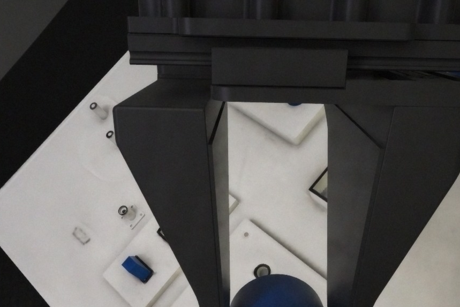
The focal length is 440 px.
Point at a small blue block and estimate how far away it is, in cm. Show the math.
Pixel: (133, 267)
Opposite edges: (126, 258), (146, 278)
Span in the image = sqrt((146 - 126)^2 + (278 - 258)^2) = 28 px
True span ≈ 2.2 cm
Distance = focal length * true span / span in the image = 440 * 2.2 / 28 = 34.6 cm
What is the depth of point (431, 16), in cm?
9.9
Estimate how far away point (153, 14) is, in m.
0.103
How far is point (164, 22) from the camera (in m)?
0.097
